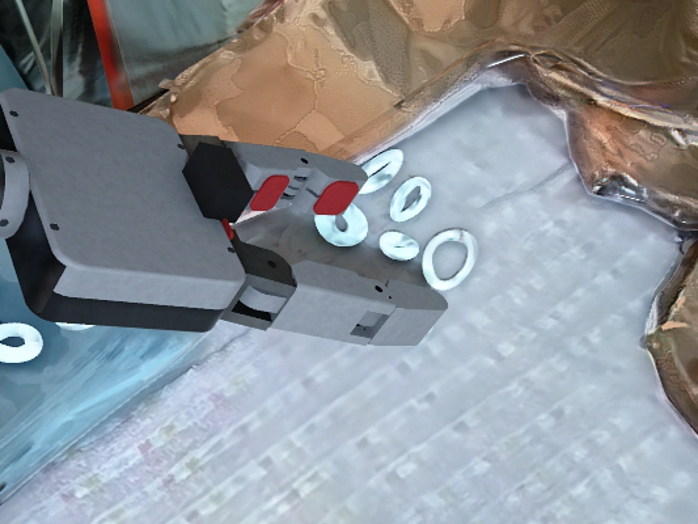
**Question:** Tell me the distance from the viewpoint to the thick white ring at (329, 231). Use cm. Answer in JSON.
**Answer:** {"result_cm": 80}

**Question:** What is the distance between the red pole at (109, 42) and the thick white ring at (329, 231), measured point to point, in cm? Answer in JSON.
**Answer:** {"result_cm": 50}

**Question:** Of the red pole at (109, 42) and the surface at (47, 423), which lies nearer to the camera? Answer in JSON.
**Answer:** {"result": "surface at (47, 423)"}

